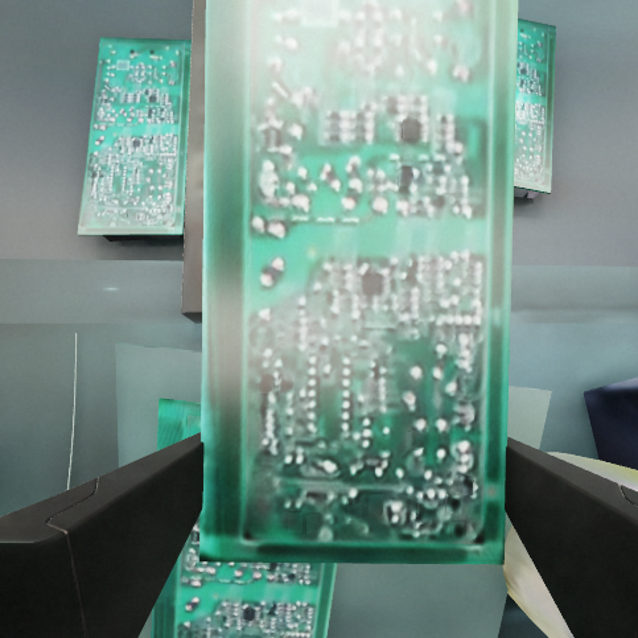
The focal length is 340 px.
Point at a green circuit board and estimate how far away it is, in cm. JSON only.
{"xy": [319, 449], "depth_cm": 9.1}
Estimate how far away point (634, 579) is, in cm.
5.7
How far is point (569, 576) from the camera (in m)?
0.07
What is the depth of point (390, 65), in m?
0.09
